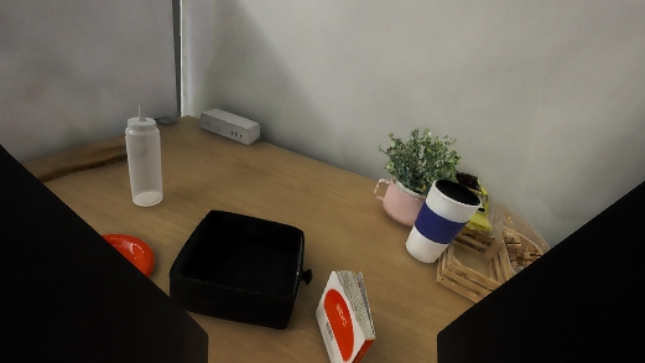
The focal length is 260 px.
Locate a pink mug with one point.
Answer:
(400, 211)

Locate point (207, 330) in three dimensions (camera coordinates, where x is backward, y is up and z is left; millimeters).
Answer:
(-329, -190, 150)

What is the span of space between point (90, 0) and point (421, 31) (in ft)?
2.535

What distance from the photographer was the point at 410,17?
64.8cm

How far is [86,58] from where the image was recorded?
1.796 ft

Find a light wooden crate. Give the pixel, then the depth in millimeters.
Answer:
(467, 271), 483 millimeters

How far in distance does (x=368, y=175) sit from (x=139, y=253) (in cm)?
66.1

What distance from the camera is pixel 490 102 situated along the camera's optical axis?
2.271 feet

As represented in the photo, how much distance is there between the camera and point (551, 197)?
0.765 meters

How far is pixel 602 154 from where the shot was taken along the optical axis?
0.690m

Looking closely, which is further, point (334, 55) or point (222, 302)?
point (334, 55)

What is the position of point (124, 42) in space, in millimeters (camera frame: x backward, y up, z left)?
(-621, 359, 513)

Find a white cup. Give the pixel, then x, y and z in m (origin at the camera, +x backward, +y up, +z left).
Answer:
(436, 213), at (-0.499, -0.059, -0.213)

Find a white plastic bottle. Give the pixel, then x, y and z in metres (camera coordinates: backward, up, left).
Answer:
[140, 179], at (-0.442, 0.006, 0.328)

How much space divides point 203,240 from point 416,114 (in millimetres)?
640

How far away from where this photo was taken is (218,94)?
0.862 metres

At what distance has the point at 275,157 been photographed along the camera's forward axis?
0.784m

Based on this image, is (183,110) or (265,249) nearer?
(265,249)

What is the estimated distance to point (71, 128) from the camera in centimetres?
56.0

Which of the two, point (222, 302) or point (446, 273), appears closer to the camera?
point (222, 302)

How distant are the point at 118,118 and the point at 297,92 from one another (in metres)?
0.509

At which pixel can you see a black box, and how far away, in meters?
(254, 254), 0.436 meters

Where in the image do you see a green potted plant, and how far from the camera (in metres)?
(419, 182), 0.586 metres
